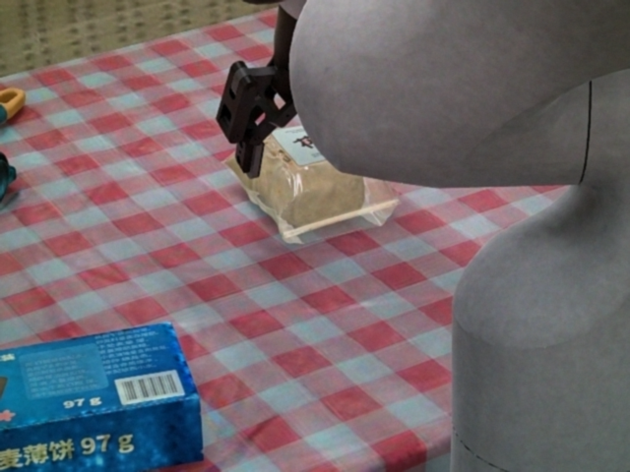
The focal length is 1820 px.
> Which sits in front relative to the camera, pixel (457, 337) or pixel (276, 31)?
pixel (457, 337)
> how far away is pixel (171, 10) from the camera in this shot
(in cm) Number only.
212
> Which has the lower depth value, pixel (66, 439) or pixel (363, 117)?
pixel (363, 117)
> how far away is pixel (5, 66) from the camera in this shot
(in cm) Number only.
201
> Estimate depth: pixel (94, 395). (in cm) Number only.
112
